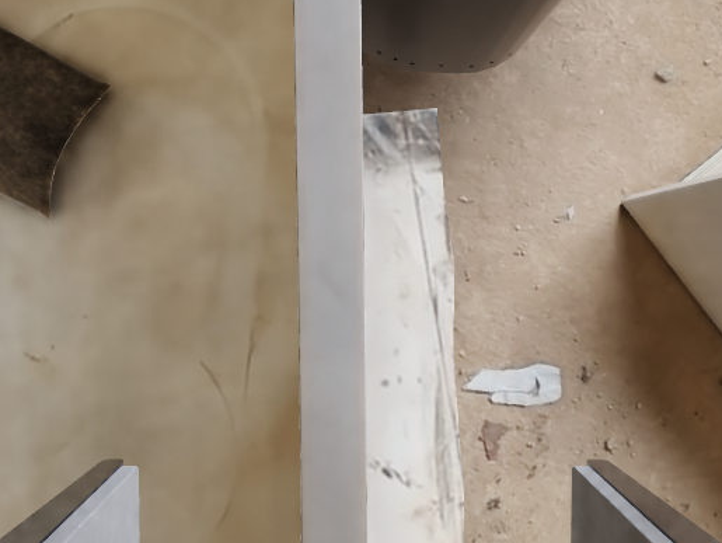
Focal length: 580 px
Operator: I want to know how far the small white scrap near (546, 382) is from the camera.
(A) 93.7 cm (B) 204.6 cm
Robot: A
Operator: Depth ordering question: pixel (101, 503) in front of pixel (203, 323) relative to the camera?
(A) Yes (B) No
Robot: A
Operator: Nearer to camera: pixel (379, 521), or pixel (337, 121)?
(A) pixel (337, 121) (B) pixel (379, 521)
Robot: A
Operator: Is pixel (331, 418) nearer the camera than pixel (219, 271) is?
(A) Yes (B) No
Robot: A
